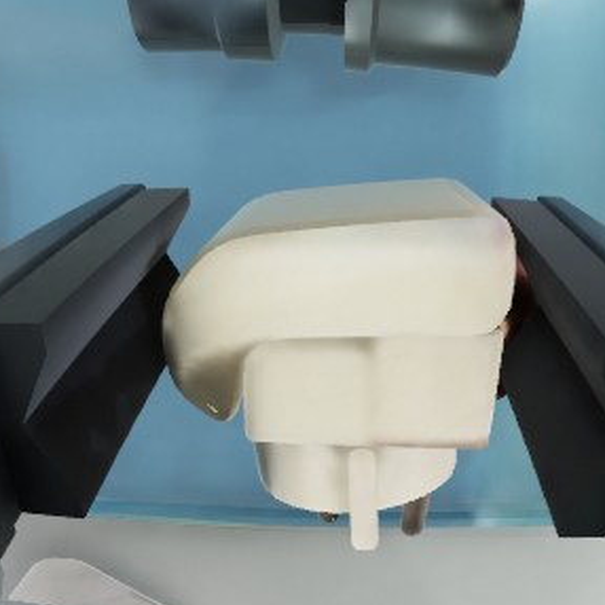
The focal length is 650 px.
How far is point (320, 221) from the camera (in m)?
0.082
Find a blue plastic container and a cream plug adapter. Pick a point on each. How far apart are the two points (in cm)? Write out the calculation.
Blue plastic container: pixel (307, 519), depth ~ 16.5 cm
Cream plug adapter: pixel (405, 280), depth ~ 8.2 cm
Gap in the image plane ~ 5.1 cm
Depth gap = 16.5 - 8.2 = 8.3 cm
Straight-line distance = sqrt(gap in the image plane**2 + depth gap**2) = sqrt(5.1**2 + 8.3**2) = 9.7 cm
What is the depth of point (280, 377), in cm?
9.0
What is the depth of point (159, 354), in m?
0.087
